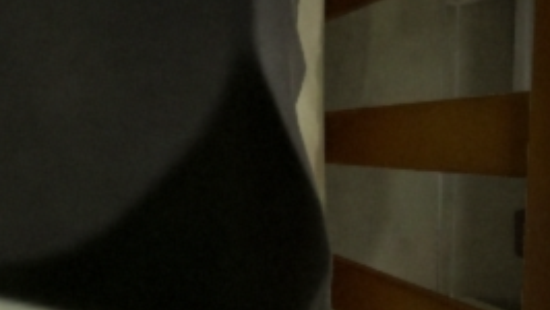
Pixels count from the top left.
How far is it from the point at <484, 275> over to the point at <406, 300>?
1) 147.9 inches 2) 252.2 inches 3) 86.8 inches 4) 50.9 inches
Answer: 4
How far would I have to move to get from the point at <220, 215> to the point at <94, 259> in a straight line?
Answer: 1.0 inches.
I want to know how far the point at <220, 215> is from the camera.
1) 7.6 inches 2) 3.6 inches
Answer: 2
Please tell me whether the point at <94, 259> or the point at <406, 300> is farther from the camera.
1) the point at <406, 300> 2) the point at <94, 259>
Answer: 1
